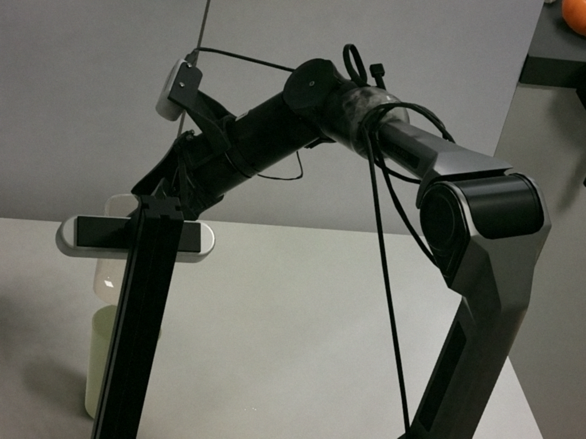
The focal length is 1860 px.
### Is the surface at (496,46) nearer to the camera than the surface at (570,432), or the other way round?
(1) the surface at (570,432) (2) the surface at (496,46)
2

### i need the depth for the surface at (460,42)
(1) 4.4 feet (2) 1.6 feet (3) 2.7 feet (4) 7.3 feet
4

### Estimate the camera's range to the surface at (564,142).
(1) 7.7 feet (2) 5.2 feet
1

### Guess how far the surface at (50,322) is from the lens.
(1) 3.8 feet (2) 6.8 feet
2

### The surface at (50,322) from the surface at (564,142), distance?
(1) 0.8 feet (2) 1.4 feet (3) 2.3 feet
3

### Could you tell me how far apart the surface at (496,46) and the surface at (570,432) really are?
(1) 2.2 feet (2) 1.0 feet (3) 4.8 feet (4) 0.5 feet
1

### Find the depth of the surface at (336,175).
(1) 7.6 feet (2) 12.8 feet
1

